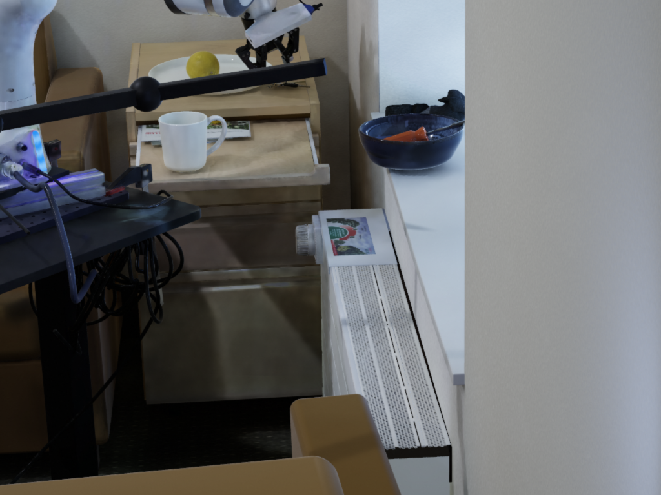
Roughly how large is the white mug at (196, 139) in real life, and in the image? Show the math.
Physical size: about 12.4 cm
Opposite edges: (162, 144), (225, 136)
Size in pixels = sqrt((225 - 162)^2 + (144 - 136)^2) = 64 px
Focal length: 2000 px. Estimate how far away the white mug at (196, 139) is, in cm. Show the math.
Distance from the camera = focal length * physical size / size in pixels = 2000 * 12.4 / 64 = 387.5 cm
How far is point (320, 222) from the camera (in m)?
3.739
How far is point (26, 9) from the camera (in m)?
3.264
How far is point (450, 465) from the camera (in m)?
2.844
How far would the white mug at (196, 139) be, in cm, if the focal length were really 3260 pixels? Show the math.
Distance from the camera = focal length * physical size / size in pixels = 3260 * 12.4 / 64 = 631.6 cm
